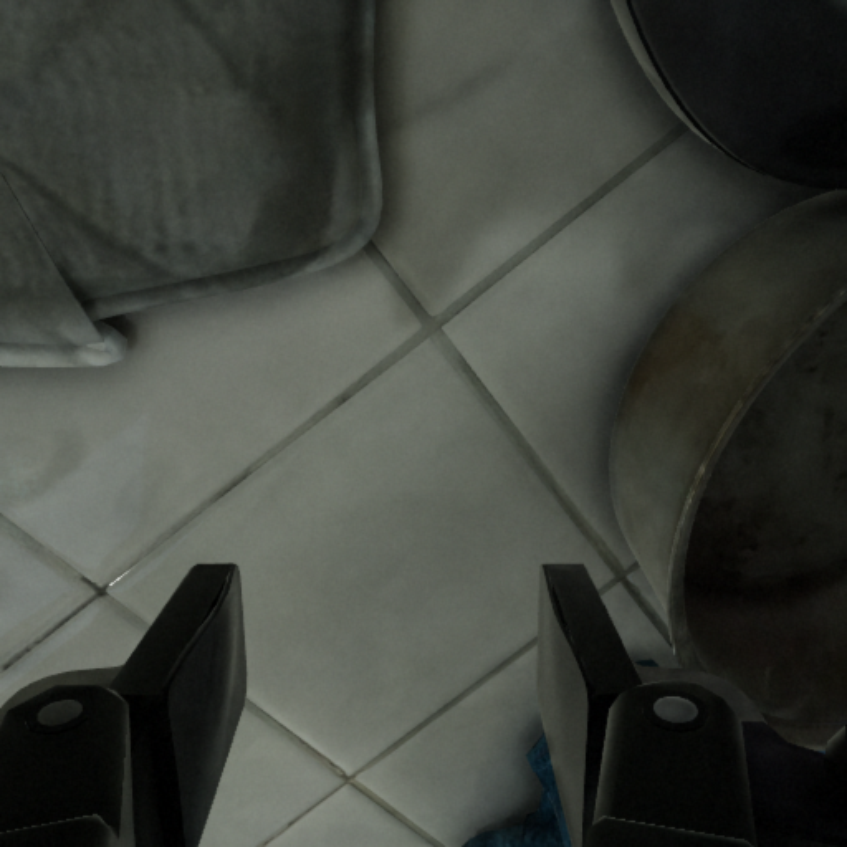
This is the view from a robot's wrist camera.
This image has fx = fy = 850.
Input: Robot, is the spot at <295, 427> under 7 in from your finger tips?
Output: yes
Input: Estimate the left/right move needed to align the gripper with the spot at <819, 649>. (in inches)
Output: right by 5.2
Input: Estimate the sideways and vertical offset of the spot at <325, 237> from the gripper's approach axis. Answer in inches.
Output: left by 0.7, then up by 2.2
